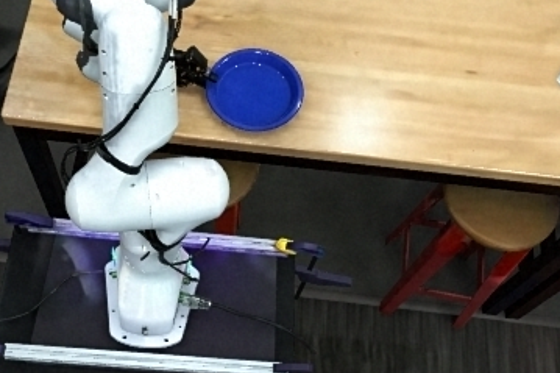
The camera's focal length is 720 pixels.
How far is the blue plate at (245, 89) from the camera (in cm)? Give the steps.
True span ≈ 22.2 cm
Edge pixels: (205, 89), (304, 89)
Apparent span = 304 − 205 = 99 px
Depth = focal length × true span ÷ apparent span = 720 × 22.2 ÷ 99 = 161.5 cm
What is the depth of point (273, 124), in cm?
158.9
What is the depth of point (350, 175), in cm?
271.8
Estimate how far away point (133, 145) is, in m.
1.03
